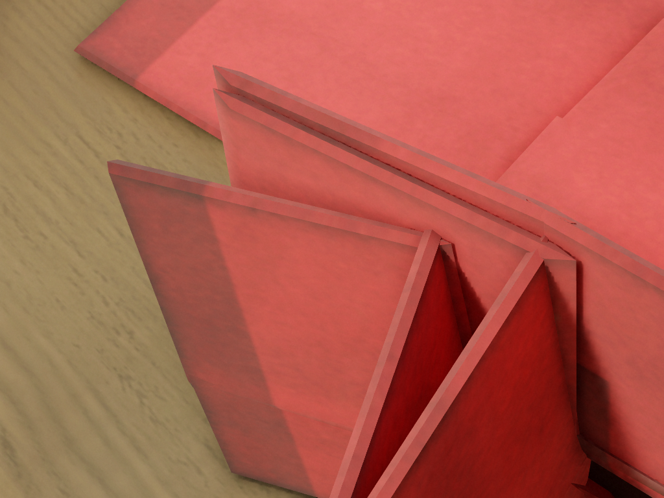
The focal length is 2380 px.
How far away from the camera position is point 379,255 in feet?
1.62

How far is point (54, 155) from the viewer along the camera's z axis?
68.1 centimetres

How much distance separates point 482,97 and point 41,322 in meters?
0.14

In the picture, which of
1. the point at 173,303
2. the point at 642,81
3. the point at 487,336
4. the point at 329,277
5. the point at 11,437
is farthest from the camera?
the point at 642,81

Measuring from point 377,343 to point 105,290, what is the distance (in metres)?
0.15

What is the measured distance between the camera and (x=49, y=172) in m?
0.68

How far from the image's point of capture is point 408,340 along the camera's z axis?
1.541 ft

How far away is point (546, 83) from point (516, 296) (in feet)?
0.74

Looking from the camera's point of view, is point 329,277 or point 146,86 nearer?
point 329,277

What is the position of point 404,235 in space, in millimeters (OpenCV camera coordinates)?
(15, -3, 486)

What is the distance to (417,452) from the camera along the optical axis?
447 mm

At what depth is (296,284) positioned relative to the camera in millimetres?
516

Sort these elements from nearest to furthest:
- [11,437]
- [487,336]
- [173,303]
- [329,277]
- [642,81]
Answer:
1. [487,336]
2. [329,277]
3. [173,303]
4. [11,437]
5. [642,81]

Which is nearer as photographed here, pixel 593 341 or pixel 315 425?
pixel 593 341

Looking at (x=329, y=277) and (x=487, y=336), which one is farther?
(x=329, y=277)

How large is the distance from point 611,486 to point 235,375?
0.343 feet

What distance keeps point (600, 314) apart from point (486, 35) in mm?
230

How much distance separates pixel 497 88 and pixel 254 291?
0.18 meters

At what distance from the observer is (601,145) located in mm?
651

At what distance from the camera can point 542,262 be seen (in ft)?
1.53

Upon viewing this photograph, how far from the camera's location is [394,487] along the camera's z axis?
44.4 centimetres

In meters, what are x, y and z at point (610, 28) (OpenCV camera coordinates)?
(0.081, -0.064, 0.692)

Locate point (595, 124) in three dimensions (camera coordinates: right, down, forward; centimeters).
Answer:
(7.3, -3.4, 65.7)
